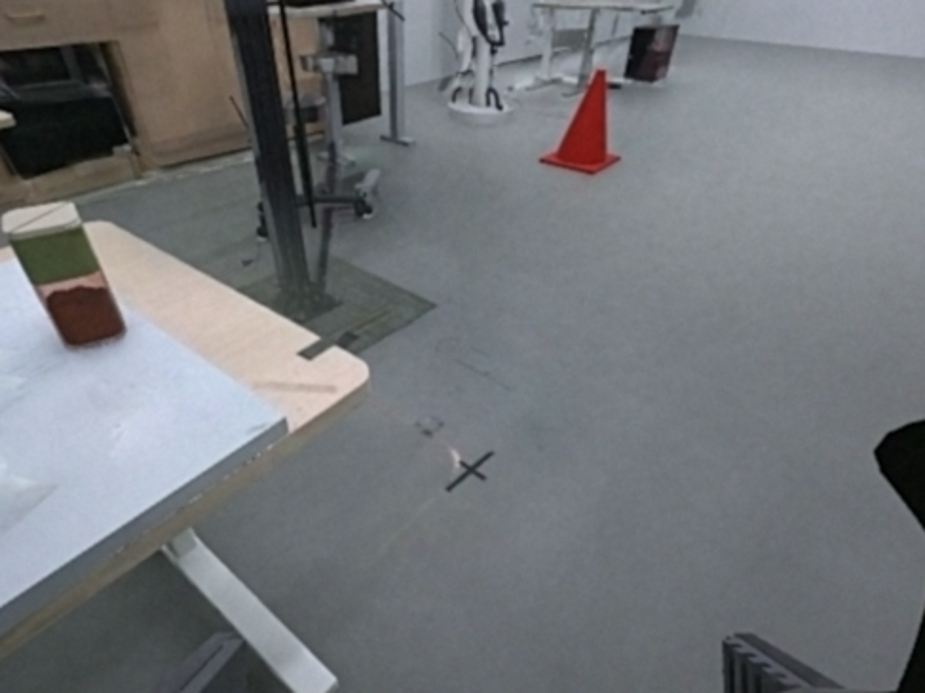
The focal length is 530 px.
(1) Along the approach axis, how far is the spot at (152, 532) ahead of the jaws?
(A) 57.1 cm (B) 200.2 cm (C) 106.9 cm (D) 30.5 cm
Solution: (D) 30.5 cm
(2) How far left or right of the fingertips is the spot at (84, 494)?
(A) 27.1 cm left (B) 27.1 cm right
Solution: (A) 27.1 cm left
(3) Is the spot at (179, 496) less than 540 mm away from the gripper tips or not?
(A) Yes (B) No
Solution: (A) Yes
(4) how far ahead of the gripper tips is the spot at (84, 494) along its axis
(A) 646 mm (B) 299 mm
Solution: (B) 299 mm
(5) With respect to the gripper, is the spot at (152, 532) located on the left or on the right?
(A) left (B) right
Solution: (A) left
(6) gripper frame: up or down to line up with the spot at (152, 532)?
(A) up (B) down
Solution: (B) down
